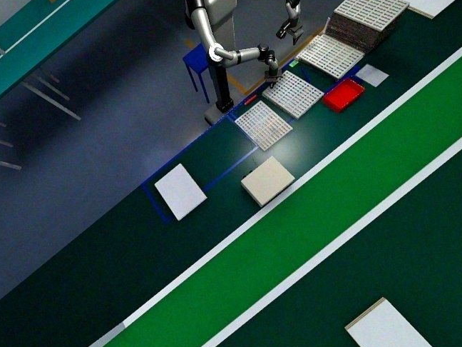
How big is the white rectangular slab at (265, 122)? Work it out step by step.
Actual size ≈ 23.9 cm
Edges: (251, 138), (275, 112)
Size in the image = sqrt((275 - 251)^2 + (138 - 112)^2) = 35 px
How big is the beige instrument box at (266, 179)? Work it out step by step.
Actual size ≈ 24.4 cm
Edges: (249, 194), (283, 167)
Size in the image = sqrt((283 - 249)^2 + (194 - 167)^2) = 43 px
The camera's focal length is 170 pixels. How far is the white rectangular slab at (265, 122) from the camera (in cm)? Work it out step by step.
Depth = focal length * actual size / size in the image = 170 * 23.9 / 35 = 116.1 cm
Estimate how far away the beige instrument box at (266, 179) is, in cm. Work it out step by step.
Depth = focal length * actual size / size in the image = 170 * 24.4 / 43 = 96.5 cm
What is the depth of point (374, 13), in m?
1.029
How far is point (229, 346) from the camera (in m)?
0.914
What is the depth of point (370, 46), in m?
1.082
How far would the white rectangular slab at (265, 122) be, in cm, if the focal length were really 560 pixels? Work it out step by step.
Depth = focal length * actual size / size in the image = 560 * 23.9 / 35 = 382.4 cm
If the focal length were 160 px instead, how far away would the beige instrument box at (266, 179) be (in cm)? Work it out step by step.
Depth = focal length * actual size / size in the image = 160 * 24.4 / 43 = 90.8 cm
